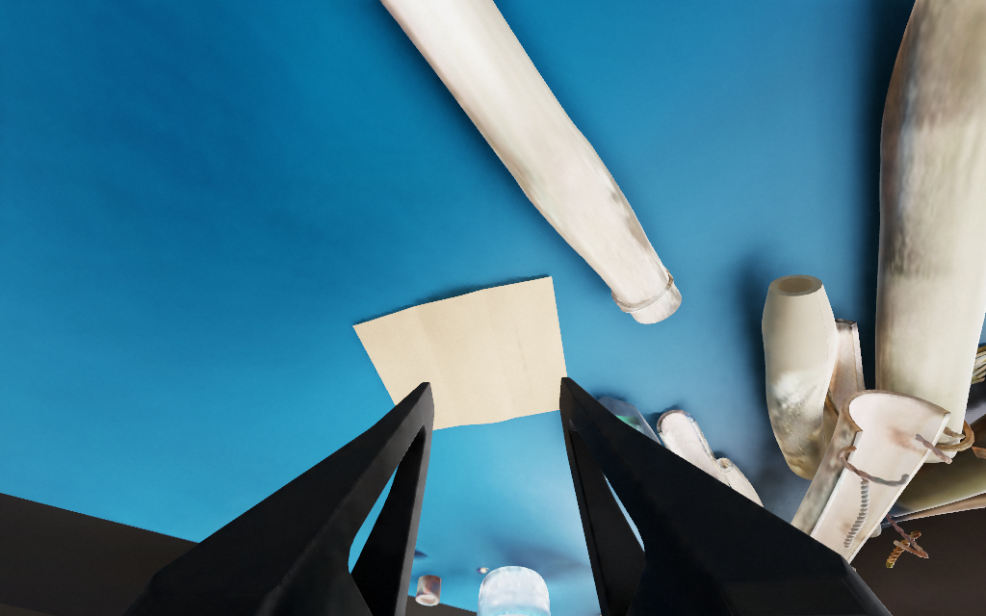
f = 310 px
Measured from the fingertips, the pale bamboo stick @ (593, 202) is 7.4 centimetres away.
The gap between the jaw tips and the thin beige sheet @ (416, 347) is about 6.1 centimetres.
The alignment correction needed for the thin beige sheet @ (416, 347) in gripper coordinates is 4.0 centimetres to the left and 1.2 centimetres down.
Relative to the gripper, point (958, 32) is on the right.
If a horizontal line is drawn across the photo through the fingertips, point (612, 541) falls below it.
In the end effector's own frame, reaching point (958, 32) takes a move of 12.4 centimetres to the right, 10.8 centimetres up and 2.2 centimetres forward.
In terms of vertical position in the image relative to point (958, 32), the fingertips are further down.
